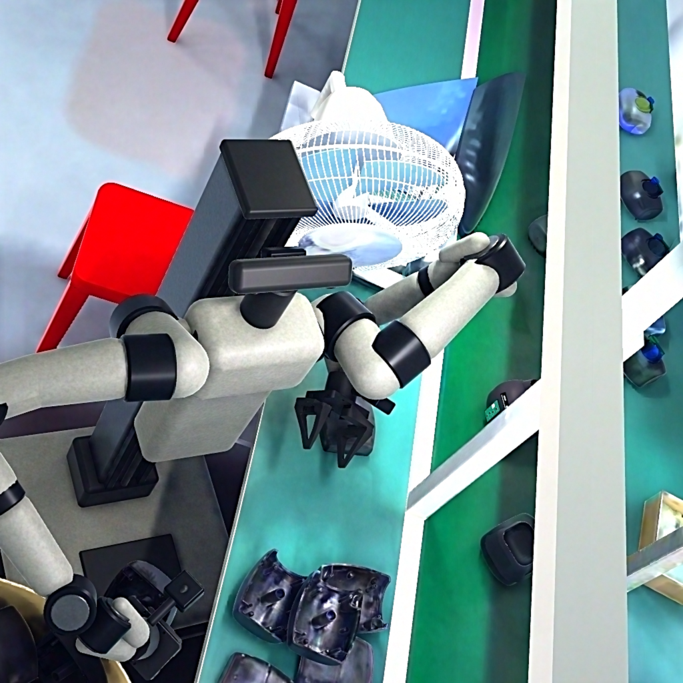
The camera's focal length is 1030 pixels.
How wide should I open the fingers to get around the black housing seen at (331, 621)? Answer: Best guess: 0.11 m.
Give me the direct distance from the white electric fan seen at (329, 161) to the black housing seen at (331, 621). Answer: Somewhere around 0.72 m.
